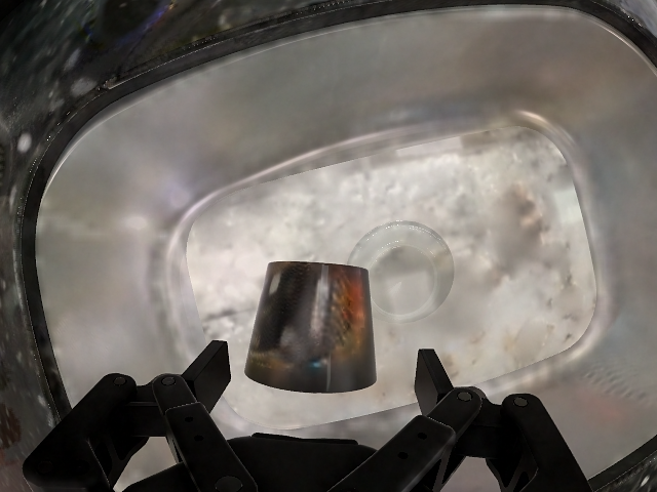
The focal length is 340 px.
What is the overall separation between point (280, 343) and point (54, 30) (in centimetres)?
27.6

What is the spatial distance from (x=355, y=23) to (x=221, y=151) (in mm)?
143

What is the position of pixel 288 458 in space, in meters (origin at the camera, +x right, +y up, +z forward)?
(-0.010, -0.054, 0.075)

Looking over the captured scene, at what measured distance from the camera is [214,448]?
0.222 ft

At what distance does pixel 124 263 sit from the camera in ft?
0.83

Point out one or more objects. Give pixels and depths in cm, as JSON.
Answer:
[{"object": "black tub", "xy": [298, 342], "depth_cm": 19.8}]

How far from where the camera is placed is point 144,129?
0.19 metres

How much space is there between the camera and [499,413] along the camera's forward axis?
0.09 meters

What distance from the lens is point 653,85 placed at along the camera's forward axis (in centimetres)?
15.1

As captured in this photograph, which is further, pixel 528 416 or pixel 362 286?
pixel 362 286

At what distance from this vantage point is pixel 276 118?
0.23 meters

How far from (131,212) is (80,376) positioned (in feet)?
0.44

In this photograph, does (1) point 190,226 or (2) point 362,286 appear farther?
(1) point 190,226

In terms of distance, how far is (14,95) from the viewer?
5.98 inches

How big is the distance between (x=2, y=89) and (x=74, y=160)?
0.353ft

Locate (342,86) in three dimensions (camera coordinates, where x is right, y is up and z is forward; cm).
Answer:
(1.0, 11.0, 21.8)

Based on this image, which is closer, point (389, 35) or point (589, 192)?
point (389, 35)

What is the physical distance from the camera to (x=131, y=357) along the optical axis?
23.5 cm
